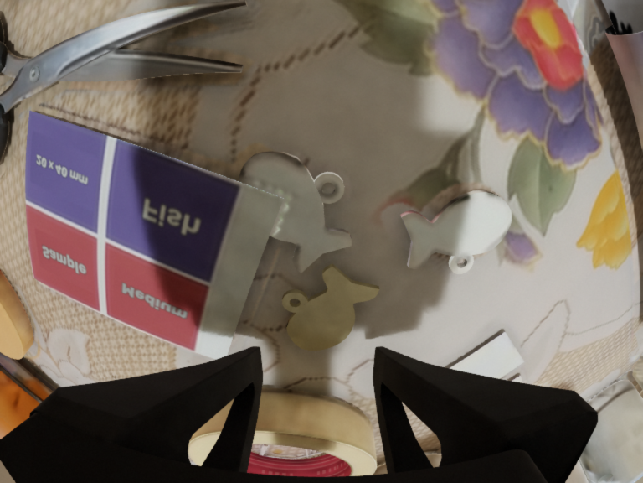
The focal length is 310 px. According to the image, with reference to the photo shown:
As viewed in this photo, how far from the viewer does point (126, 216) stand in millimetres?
93

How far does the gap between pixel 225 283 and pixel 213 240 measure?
0.058ft

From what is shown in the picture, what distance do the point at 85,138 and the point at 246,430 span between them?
0.108m

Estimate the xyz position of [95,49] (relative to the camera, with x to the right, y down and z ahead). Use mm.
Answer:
(-68, -58, 62)

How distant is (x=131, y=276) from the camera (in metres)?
0.105

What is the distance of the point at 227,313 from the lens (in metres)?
0.112

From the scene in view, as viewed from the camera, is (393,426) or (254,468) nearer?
(393,426)

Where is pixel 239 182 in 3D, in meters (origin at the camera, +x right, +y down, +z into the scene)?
(-0.024, -0.017, 0.087)

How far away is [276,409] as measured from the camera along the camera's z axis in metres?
0.126

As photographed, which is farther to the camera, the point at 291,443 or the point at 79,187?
the point at 291,443

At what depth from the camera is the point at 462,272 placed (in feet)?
0.339

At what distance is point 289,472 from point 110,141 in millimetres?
218

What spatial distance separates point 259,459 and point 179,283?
0.153 m

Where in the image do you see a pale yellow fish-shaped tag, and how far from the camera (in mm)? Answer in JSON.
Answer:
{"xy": [306, 325], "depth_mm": 114}

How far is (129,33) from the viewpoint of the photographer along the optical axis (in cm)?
6.1

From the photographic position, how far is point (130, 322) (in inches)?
4.60

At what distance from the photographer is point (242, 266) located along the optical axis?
10.2cm

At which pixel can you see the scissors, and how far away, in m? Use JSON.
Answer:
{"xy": [76, 54], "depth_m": 0.062}

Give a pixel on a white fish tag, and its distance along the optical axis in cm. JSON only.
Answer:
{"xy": [296, 217], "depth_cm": 9.3}

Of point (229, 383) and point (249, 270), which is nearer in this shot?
point (229, 383)
